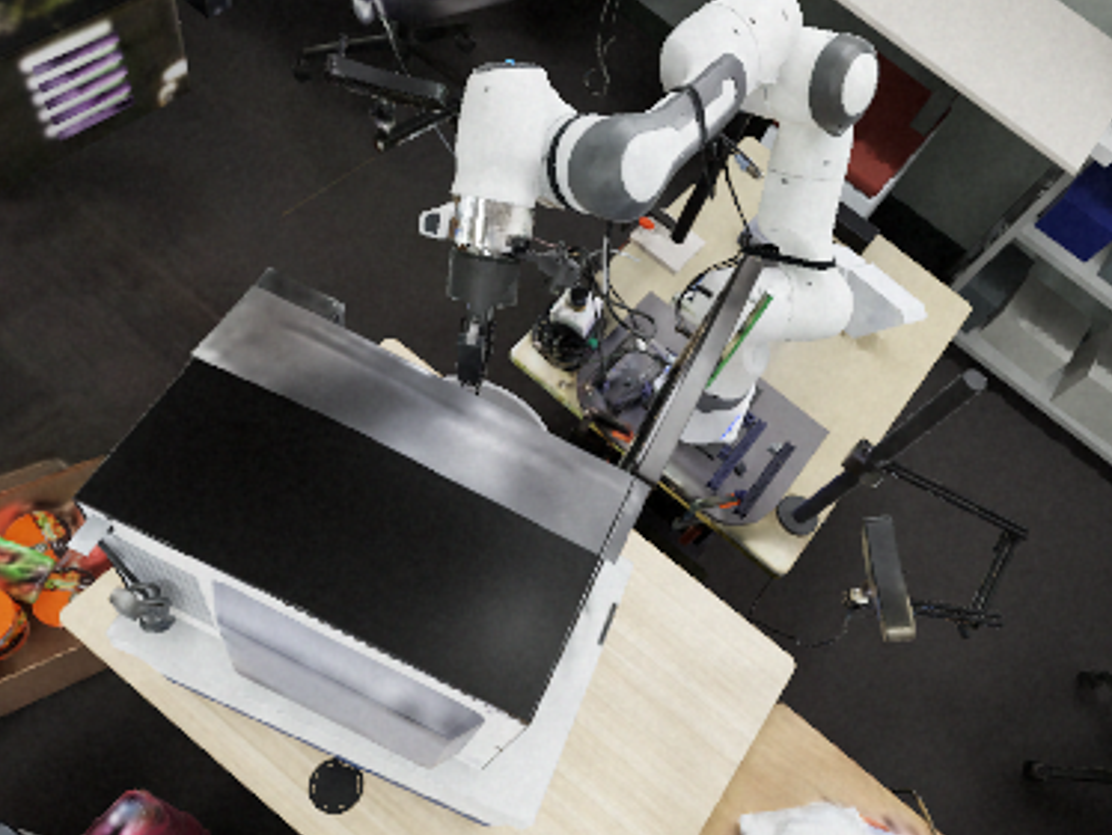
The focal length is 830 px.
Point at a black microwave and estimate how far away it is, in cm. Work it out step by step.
Pixel: (399, 542)
Endpoints: (226, 317), (623, 544)
Apparent size = √((623 − 226)² + (544 − 317)²) = 457 px
Actual size ≈ 43.7 cm
Distance from the camera = focal length × actual size / apparent size = 830 × 43.7 / 457 = 79.4 cm
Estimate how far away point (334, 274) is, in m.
2.477
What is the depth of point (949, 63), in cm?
205.1
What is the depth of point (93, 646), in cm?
117.6
